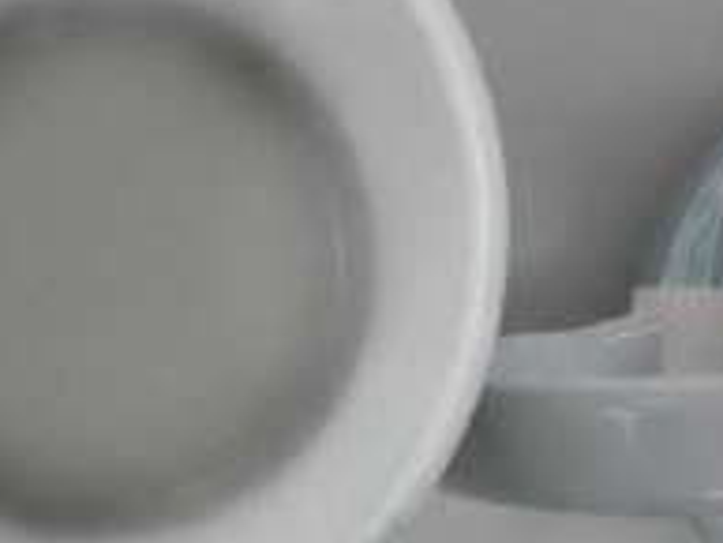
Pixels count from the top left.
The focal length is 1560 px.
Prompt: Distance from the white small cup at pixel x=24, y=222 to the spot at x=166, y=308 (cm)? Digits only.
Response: 1.6

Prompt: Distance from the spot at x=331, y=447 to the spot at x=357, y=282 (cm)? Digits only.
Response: 2.1

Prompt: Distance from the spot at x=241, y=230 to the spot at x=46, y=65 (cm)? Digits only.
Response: 2.4

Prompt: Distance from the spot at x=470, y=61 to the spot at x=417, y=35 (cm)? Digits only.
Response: 0.4

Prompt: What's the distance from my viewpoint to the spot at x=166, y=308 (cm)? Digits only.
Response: 14.8

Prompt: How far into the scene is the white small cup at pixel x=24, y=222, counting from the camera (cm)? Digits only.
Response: 14.8

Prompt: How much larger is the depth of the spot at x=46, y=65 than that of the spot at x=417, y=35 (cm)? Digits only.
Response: 5.1

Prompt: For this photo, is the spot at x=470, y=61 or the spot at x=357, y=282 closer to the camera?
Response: spot at x=470, y=61

